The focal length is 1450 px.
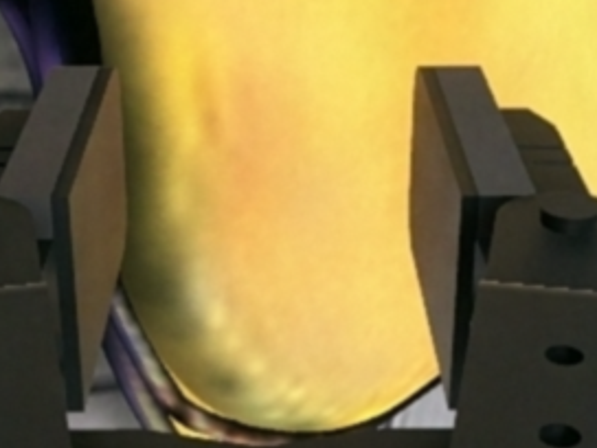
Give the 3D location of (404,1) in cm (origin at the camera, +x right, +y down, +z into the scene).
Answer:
(1.4, -3.0, 19.7)

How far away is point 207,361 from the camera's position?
0.661 feet

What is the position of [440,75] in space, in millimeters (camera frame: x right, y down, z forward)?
(15, -16, 153)

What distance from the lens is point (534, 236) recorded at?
11.7 centimetres

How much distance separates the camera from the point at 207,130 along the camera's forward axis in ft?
0.618

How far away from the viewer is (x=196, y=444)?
0.093 meters

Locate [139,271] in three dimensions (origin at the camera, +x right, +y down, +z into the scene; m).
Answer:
(-0.021, 0.006, 0.194)

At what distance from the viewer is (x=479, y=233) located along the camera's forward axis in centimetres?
12.7

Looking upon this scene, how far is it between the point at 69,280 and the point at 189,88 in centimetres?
6.2

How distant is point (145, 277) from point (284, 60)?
34 mm

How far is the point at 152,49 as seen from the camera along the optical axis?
0.602 ft

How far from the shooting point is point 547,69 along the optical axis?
8.58 inches

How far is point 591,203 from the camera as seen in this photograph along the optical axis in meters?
0.119

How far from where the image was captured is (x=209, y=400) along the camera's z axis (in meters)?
0.209
